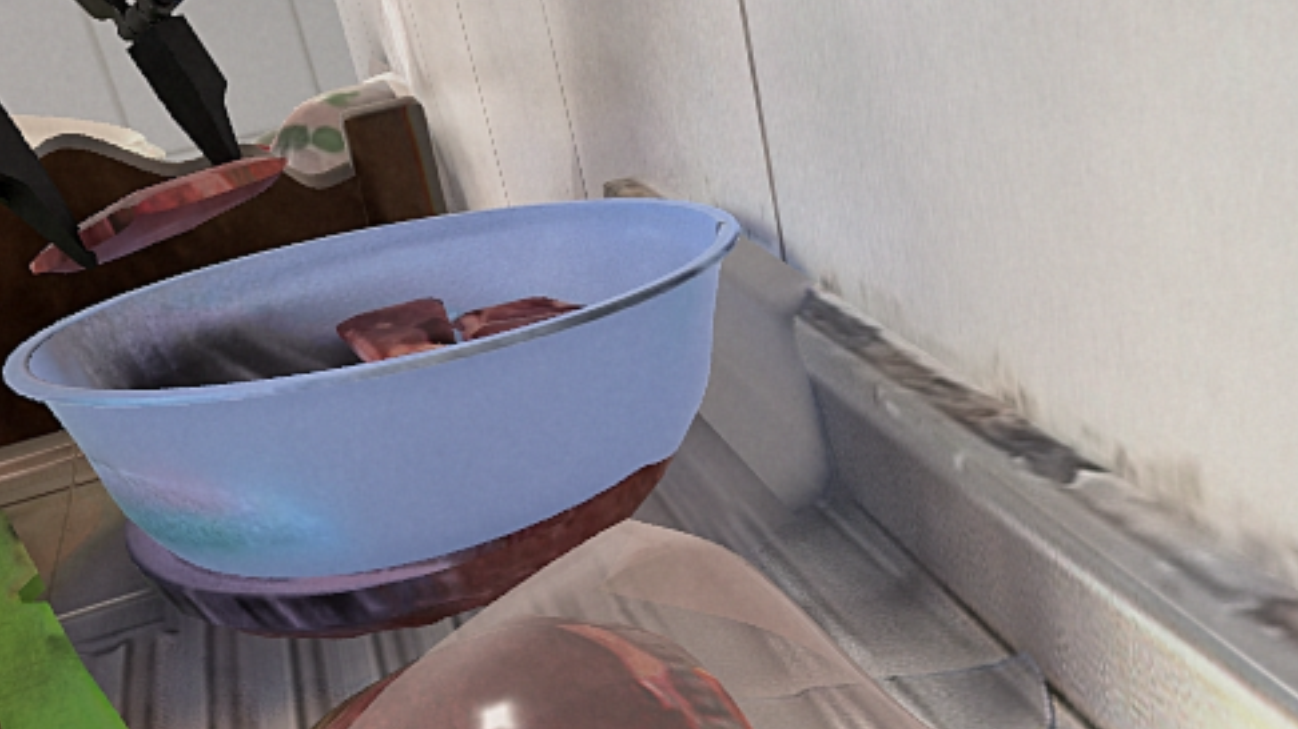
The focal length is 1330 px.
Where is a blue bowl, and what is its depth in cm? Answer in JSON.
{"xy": [257, 412], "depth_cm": 36.5}
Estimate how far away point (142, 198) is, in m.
0.395
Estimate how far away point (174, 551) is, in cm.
42.2
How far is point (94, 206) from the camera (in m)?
0.670
